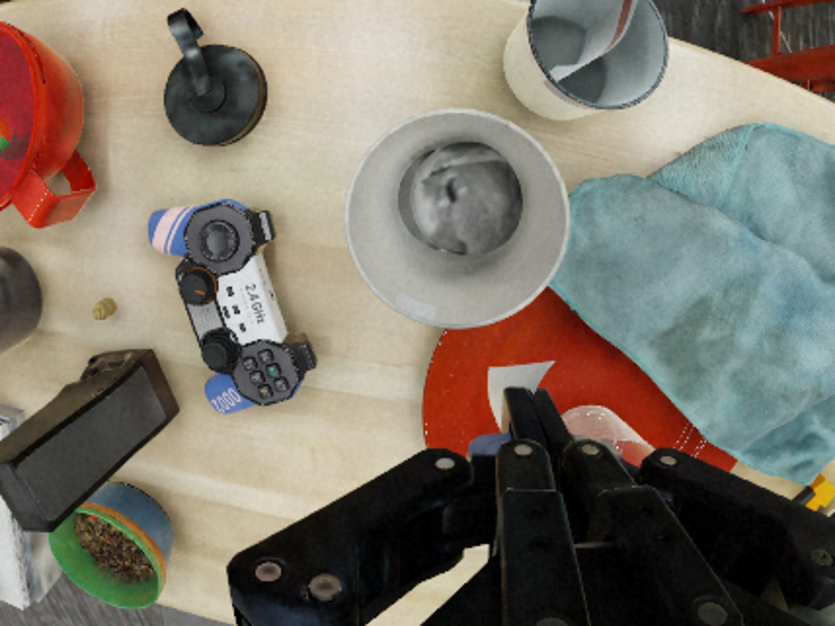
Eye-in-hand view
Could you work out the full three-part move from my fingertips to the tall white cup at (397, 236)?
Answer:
Left: 0.048 meters, up: 0.029 meters and forward: 0.179 meters.
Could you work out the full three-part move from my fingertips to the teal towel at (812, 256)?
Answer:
Right: 0.261 meters, up: 0.034 meters and forward: 0.189 meters.
